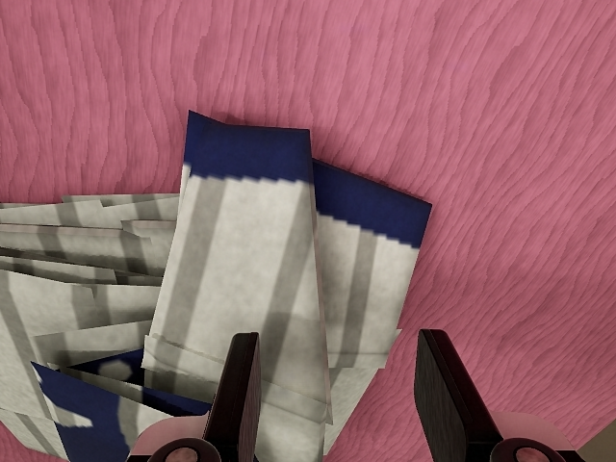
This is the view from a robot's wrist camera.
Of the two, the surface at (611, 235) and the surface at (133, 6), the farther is the surface at (611, 235).
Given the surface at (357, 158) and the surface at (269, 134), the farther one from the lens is the surface at (357, 158).
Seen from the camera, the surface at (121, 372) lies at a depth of 13 centimeters.
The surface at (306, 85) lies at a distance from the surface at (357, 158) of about 3 centimeters.
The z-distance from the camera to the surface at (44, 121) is 14 centimeters.
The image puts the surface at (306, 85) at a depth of 13 centimeters.
